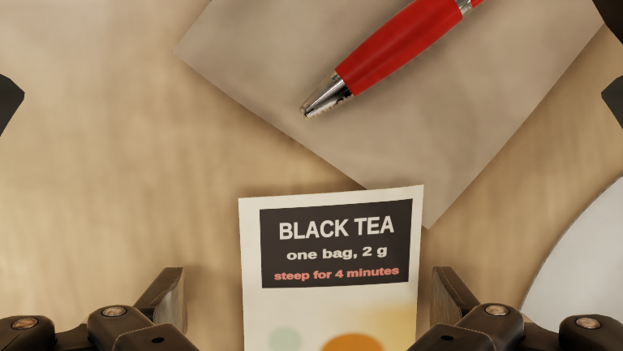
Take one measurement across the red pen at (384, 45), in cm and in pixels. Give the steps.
Actual span ≈ 1.2 cm
Opposite edges: (374, 32), (401, 67)
Span in pixels = √((401 - 374)² + (67 - 32)²) = 44 px
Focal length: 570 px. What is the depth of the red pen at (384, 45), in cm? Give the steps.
Distance = focal length × actual span / span in pixels = 570 × 1.2 / 44 = 15.5 cm
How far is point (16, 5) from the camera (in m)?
0.173
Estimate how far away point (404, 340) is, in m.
0.184
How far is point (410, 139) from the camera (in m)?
0.174
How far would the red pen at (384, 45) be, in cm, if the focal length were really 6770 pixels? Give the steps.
Distance = focal length × actual span / span in pixels = 6770 × 1.2 / 44 = 184.6 cm
